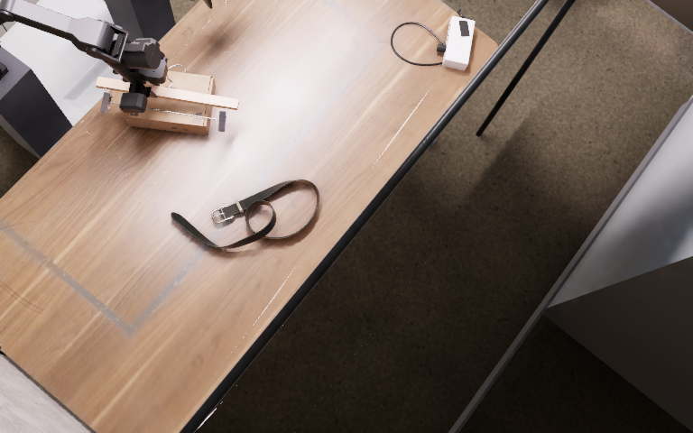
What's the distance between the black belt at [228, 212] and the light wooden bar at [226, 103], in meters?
approximately 0.28 m
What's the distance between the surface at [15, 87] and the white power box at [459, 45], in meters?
approximately 1.20 m
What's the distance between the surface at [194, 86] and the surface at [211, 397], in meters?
approximately 1.09 m
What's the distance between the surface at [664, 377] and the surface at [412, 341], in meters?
approximately 0.87 m
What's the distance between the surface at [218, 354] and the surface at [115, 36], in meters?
approximately 1.29 m
